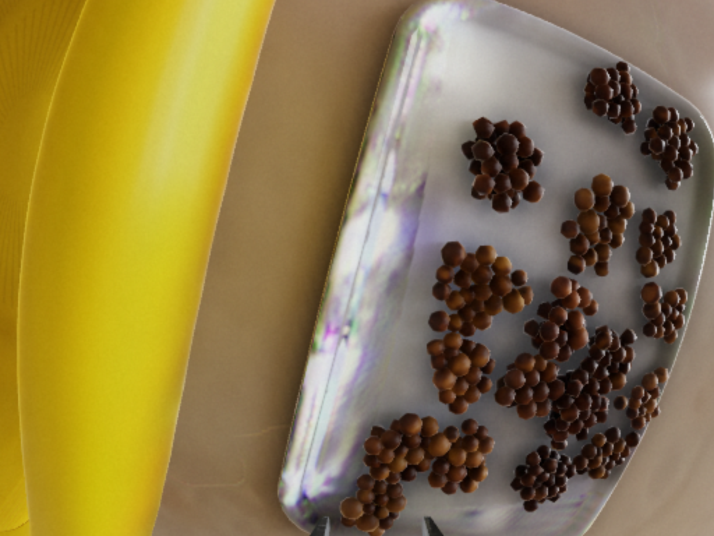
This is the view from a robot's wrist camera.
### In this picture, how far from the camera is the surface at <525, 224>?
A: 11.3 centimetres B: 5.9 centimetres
A: 11.3 centimetres

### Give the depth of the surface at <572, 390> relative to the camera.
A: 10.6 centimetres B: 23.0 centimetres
A: 10.6 centimetres

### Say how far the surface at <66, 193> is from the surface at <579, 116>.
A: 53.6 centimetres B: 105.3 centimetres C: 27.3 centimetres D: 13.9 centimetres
D: 13.9 centimetres

